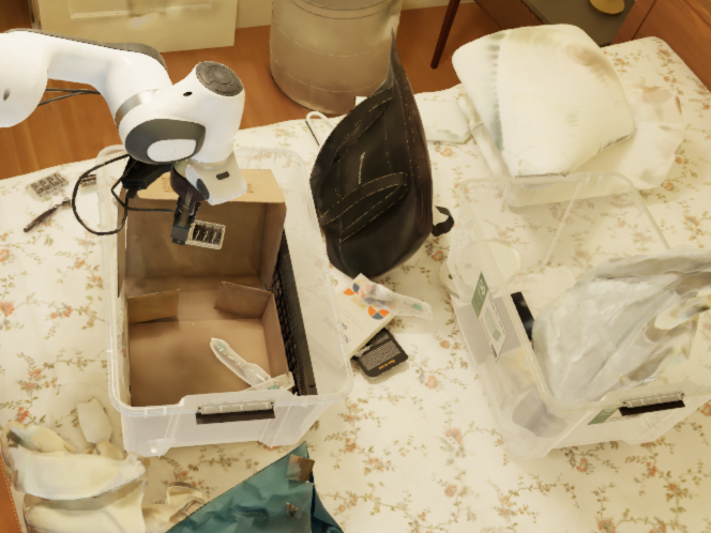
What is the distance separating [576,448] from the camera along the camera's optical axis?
1.689 metres

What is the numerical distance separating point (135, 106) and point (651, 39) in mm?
1928

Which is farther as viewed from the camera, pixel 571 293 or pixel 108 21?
pixel 108 21

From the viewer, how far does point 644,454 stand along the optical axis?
1.720 metres

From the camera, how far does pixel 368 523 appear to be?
1.491m

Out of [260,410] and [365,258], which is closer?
[260,410]

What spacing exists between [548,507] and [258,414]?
623 millimetres

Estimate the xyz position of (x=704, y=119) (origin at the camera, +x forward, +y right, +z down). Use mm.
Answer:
(2395, 969, -409)

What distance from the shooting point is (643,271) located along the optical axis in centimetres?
156.8

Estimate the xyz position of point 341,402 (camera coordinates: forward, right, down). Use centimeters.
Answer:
(163.4, -2.8, 26.5)

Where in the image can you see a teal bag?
[283, 518]

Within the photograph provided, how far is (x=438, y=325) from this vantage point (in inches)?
70.86

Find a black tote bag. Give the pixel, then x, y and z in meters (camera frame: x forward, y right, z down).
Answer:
(388,139), at (1.761, 0.067, -0.262)

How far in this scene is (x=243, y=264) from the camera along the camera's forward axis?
1730mm

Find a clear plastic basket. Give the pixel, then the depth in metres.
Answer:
(272,421), 1.453 metres

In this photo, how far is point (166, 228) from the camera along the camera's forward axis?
163.2 centimetres

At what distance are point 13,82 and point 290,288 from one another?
750 millimetres

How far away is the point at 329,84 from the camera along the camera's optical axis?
301.9 centimetres

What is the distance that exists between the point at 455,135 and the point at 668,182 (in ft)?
1.895

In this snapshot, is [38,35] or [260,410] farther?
[260,410]
